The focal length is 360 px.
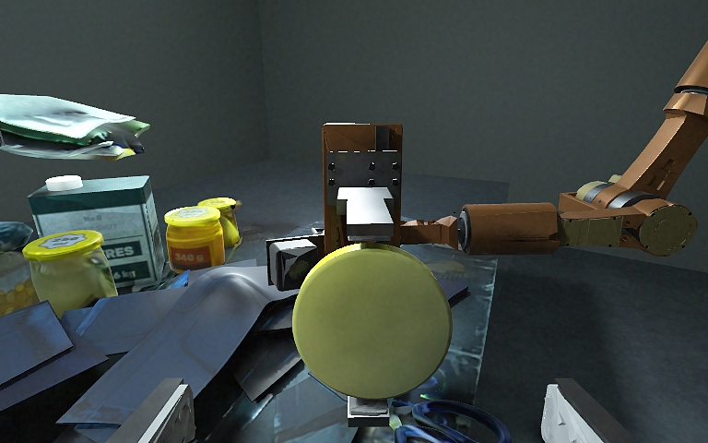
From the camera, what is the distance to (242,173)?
4.297 ft

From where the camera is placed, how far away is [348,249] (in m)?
0.129

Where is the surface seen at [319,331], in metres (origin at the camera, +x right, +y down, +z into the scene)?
(-0.013, 0.040, 0.131)

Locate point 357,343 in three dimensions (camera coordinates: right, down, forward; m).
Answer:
(0.001, 0.045, 0.132)

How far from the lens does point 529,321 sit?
5.559ft

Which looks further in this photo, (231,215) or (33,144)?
(231,215)

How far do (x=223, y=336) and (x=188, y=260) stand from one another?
0.919 feet

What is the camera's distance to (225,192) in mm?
1070

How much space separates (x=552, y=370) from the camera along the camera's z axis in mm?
1396

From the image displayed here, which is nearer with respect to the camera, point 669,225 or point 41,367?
point 41,367

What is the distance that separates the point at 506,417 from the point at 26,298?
1.304m

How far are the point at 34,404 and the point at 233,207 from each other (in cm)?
40.0

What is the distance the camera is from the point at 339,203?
0.527 ft

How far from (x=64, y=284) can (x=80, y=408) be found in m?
0.191

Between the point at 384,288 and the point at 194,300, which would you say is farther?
the point at 194,300

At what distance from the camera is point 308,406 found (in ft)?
1.067

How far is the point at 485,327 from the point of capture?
0.462 m
